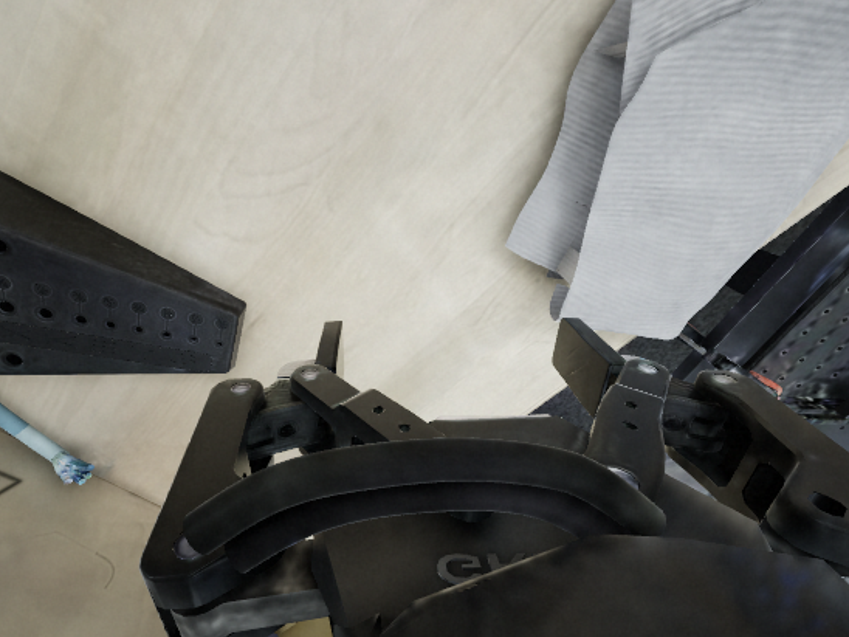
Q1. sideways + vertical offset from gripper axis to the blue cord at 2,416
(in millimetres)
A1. left by 318 and down by 122

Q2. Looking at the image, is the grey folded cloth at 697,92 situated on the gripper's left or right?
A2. right

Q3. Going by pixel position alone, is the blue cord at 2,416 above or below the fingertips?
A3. below

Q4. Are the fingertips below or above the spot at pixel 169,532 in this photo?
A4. above

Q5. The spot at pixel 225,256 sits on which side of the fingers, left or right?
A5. left

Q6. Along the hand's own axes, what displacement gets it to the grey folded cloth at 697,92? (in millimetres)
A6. right by 110, up by 89 and forward by 42

